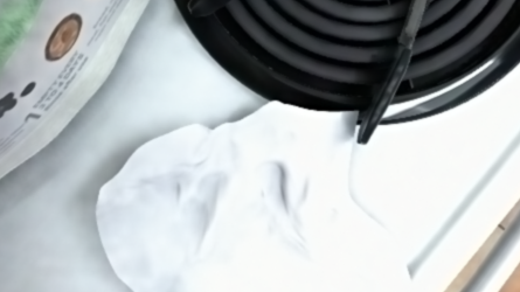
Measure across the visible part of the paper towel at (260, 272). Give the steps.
Real span ≈ 14.2 cm
Opposite edges: (133, 290), (400, 253)
Span in pixels = √((400 - 133)² + (290 - 253)²) = 270 px
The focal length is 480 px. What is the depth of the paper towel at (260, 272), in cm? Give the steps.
Distance from the camera = focal length × real span / span in pixels = 480 × 14.2 / 270 = 25.2 cm
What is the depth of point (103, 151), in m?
0.273
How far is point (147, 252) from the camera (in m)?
0.233
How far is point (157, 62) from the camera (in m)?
0.274
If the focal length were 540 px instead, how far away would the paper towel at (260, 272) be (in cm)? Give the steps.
Distance from the camera = focal length × real span / span in pixels = 540 × 14.2 / 270 = 28.4 cm
